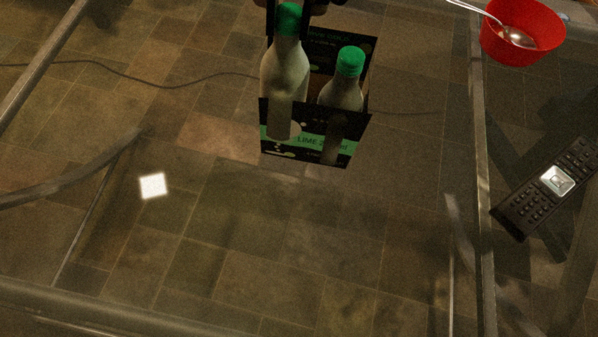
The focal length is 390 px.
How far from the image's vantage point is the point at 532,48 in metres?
0.621

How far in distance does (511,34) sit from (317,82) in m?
0.386

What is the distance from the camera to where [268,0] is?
31.1 centimetres

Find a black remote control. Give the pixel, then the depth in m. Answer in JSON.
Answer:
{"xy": [531, 211], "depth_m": 0.455}

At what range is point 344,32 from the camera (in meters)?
0.377

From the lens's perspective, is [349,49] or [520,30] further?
[520,30]

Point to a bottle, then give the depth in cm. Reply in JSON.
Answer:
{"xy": [286, 80], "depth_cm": 37.2}

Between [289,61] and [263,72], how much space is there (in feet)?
0.106

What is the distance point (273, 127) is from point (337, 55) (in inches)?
4.02

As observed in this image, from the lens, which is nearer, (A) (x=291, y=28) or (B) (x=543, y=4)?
(A) (x=291, y=28)

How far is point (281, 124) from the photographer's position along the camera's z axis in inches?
16.89

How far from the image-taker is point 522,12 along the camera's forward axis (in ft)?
2.065

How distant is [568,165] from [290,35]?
0.389 metres

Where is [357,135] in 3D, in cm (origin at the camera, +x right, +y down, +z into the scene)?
(6.4, -3.6, 43.1)

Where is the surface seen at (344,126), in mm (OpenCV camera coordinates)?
(49, -45, 419)

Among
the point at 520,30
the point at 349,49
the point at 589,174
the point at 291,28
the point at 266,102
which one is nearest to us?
the point at 291,28

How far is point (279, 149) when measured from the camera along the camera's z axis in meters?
0.482

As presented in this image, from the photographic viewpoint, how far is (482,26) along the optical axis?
60.0 cm

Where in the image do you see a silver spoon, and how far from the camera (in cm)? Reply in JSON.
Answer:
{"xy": [518, 35], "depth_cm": 63.0}

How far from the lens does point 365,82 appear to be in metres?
0.451
